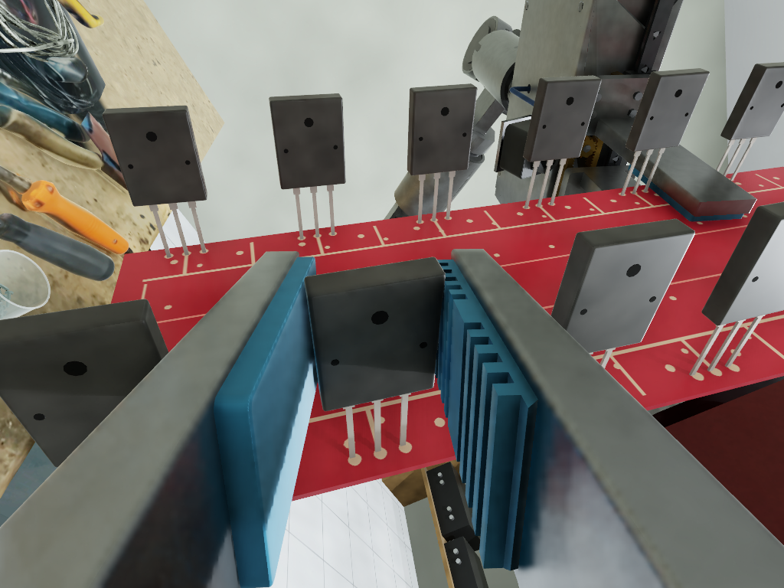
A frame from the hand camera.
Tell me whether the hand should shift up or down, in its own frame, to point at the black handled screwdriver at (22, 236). down
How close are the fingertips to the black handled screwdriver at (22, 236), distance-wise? 17.4 inches
